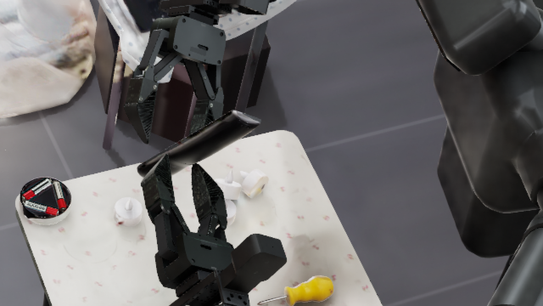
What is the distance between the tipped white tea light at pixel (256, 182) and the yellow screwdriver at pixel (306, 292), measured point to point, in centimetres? around 18 centimeters
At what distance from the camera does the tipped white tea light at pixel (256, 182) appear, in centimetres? around 220 centimeters
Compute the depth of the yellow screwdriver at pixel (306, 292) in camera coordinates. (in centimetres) around 211 centimeters
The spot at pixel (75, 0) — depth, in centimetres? around 393 centimeters
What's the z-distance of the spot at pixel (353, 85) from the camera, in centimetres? around 397 centimeters
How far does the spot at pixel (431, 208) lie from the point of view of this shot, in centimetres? around 376 centimeters
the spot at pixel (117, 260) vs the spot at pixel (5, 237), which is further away the spot at pixel (5, 237)
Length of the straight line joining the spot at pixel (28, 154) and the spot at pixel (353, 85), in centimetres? around 82 centimeters
